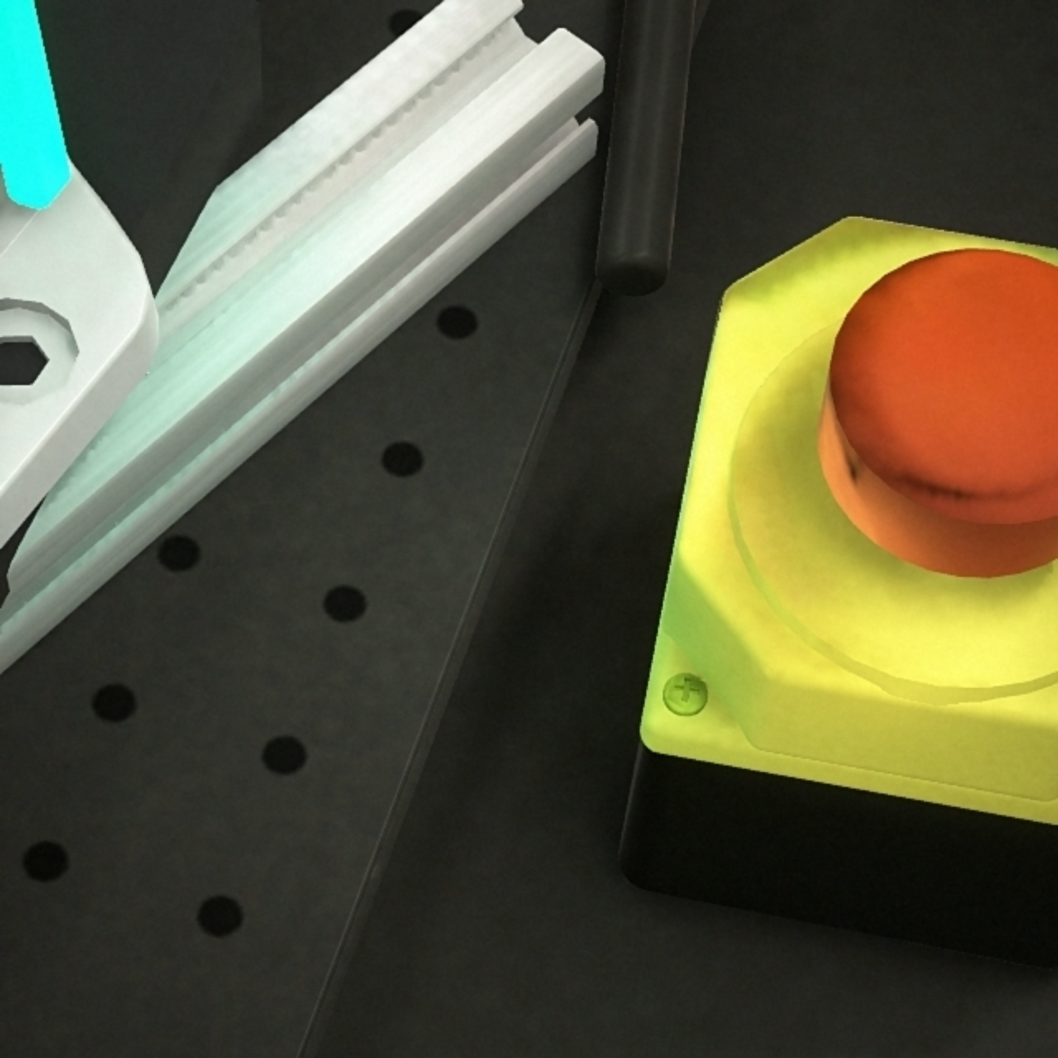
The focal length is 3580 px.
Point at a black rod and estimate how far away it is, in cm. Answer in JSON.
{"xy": [640, 271], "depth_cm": 54.1}
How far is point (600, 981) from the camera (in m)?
0.505
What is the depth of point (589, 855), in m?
0.515
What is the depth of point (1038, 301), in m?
0.448
